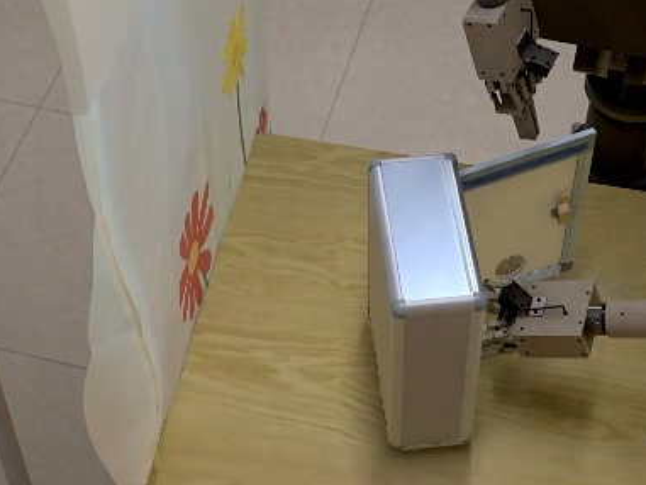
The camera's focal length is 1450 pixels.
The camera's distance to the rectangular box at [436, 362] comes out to 155cm.
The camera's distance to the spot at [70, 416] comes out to 260cm.
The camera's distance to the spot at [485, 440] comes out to 170cm.
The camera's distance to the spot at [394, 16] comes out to 327cm.
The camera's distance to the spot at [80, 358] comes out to 268cm.
